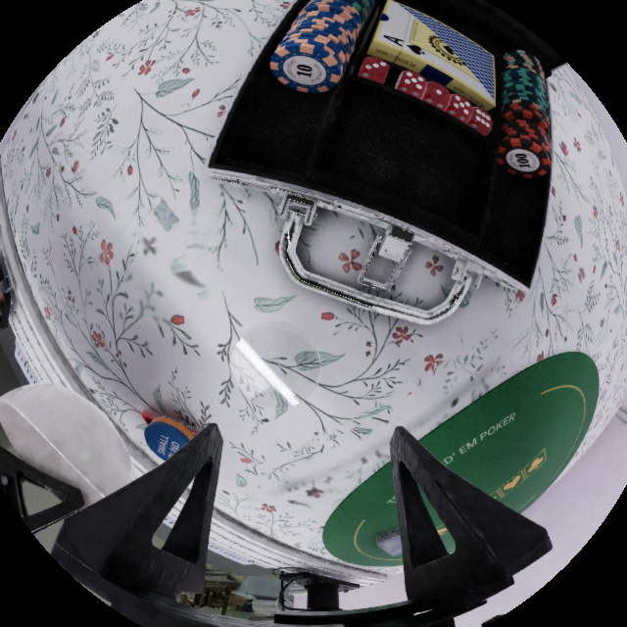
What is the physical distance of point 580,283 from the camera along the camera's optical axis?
0.139 metres

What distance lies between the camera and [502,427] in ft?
0.578

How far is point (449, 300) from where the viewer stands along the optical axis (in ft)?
0.431

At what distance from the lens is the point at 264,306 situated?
0.146m

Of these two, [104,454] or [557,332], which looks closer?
[104,454]

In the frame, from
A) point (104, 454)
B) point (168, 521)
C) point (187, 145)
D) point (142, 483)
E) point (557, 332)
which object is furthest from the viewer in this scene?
point (168, 521)

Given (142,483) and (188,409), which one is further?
(188,409)

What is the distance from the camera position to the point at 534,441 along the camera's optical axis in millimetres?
189

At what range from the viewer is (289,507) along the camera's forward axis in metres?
0.204

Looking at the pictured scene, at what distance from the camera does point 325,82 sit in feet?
0.308

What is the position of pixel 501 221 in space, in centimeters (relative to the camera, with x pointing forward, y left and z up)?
(12.6, -12.9, 6.3)

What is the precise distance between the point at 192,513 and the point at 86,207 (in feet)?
0.718

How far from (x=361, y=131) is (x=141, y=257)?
0.525ft

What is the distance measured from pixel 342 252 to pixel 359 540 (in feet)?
1.172

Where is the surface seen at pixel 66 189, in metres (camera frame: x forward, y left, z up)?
(0.117, 0.218, 0.109)

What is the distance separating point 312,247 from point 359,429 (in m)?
0.136

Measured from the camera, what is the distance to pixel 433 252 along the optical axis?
0.137 meters
